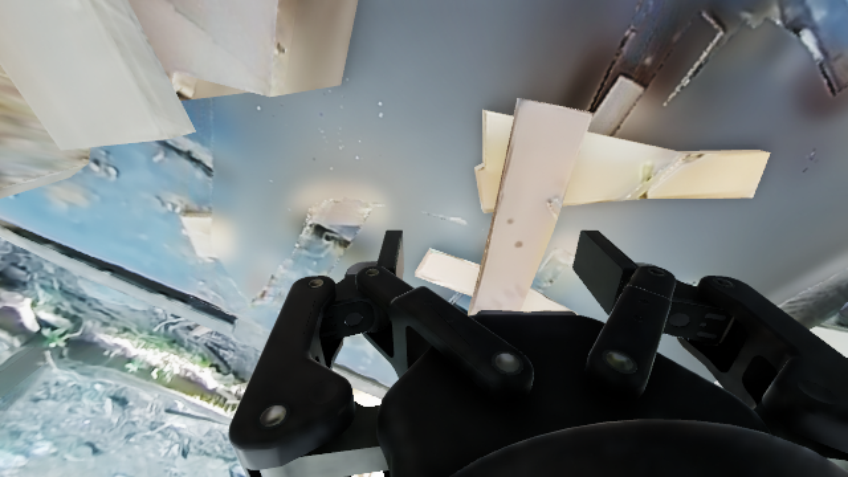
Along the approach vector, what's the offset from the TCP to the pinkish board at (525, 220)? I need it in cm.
16
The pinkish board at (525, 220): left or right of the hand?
right
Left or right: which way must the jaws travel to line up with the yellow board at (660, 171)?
right
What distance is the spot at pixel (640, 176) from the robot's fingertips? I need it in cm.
26
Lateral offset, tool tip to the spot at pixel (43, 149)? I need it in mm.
362 to the left
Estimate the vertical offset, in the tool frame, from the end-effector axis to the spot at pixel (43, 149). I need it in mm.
21 up
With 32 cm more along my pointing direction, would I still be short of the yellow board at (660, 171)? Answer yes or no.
no
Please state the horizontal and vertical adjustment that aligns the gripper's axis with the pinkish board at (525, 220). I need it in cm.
7 to the right, 6 down
